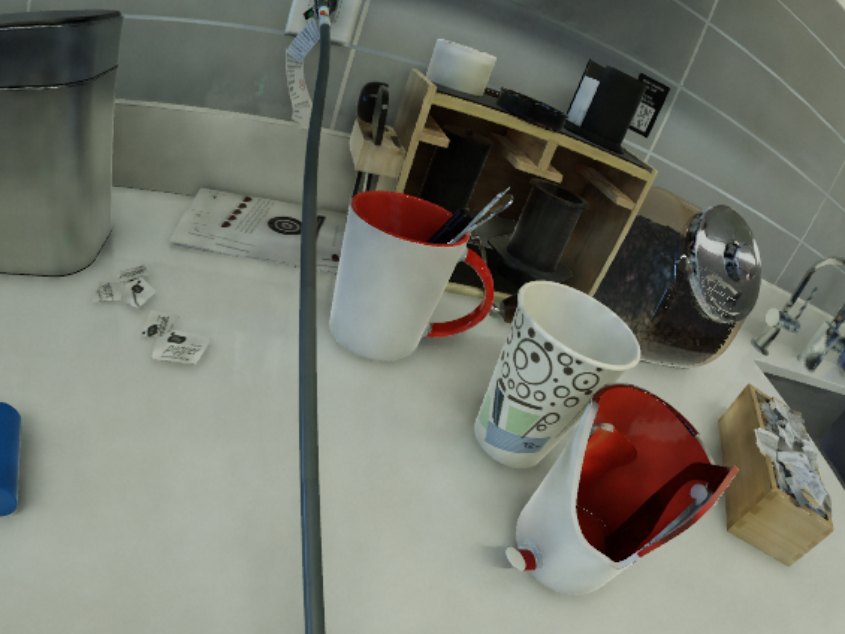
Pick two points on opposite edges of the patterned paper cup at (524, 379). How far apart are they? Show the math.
True size ~ 13.0 cm
Endpoints: (474, 430), (601, 303)
Size in pixels = sqrt((601 - 474)**2 + (430 - 303)**2) = 180 px
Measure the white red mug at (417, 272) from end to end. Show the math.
True size ~ 12.8 cm
Endpoints: (403, 357), (429, 201)
Size in pixels = sqrt((429 - 403)**2 + (357 - 201)**2) = 158 px
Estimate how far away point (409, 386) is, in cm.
37.6
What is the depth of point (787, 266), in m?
0.702
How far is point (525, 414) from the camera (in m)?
0.305
